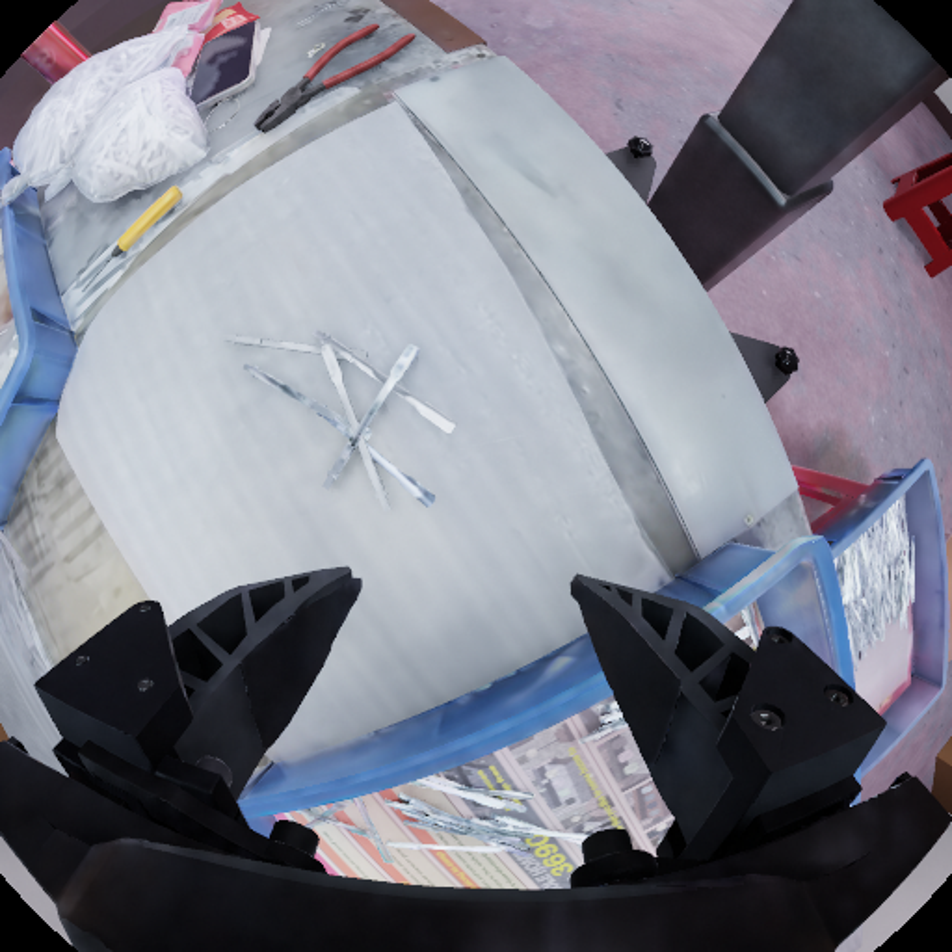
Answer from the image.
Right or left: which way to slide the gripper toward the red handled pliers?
Left

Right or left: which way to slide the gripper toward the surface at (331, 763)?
Left

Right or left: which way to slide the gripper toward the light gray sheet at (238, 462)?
Left

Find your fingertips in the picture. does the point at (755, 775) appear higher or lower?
Lower

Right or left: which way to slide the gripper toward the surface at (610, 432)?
Right

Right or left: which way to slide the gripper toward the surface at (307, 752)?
Left

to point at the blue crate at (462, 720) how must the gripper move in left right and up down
Left: 0.4 cm and down: 11.5 cm

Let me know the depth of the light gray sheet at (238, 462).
24.0 cm

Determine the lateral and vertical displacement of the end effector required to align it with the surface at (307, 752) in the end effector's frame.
Left: 11.6 cm and down: 18.4 cm

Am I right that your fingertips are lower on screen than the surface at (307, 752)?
No

